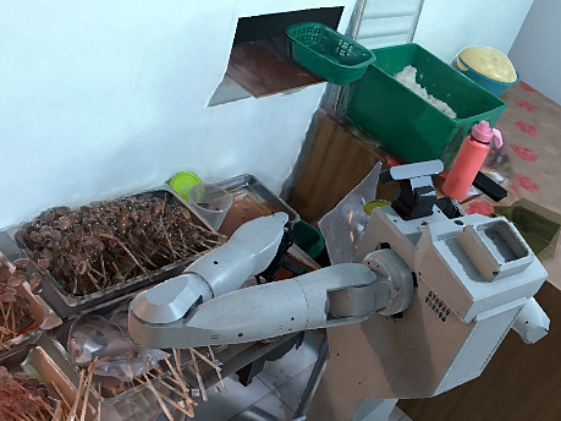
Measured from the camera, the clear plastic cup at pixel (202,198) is 2.29 meters away.
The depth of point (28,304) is 1.79 meters.
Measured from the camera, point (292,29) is 2.33 meters away.
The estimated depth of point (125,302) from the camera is 1.91 meters.
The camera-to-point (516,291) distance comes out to 1.50 meters.
